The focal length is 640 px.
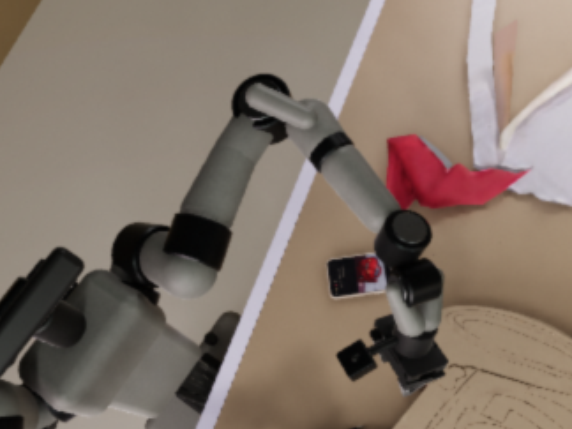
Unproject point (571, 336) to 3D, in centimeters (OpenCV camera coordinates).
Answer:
(48.3, 20.8, 107.9)

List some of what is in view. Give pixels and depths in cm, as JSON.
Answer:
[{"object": "red cloth", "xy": [413, 172], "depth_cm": 124.5}, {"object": "orange-brown strip", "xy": [505, 60], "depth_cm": 133.4}]

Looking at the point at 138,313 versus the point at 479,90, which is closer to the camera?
the point at 138,313

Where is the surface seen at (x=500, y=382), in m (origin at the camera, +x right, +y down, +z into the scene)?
(0.359, 0.282, 1.063)

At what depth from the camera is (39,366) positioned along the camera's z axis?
887mm

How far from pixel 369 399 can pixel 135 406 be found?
0.41 meters

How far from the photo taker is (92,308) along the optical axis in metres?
0.91

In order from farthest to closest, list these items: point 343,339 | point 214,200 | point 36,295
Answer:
point 343,339 > point 214,200 > point 36,295

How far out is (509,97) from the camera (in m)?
1.30

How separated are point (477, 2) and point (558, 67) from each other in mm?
227

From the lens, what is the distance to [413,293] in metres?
0.81

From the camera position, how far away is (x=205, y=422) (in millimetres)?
1148

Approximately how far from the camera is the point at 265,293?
122.6 centimetres

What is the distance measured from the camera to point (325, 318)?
118.7 cm

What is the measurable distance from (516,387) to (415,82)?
25.54 inches

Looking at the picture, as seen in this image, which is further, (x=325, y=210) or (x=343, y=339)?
(x=325, y=210)

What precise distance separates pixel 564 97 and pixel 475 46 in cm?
20.6

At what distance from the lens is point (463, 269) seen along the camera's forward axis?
1.18m
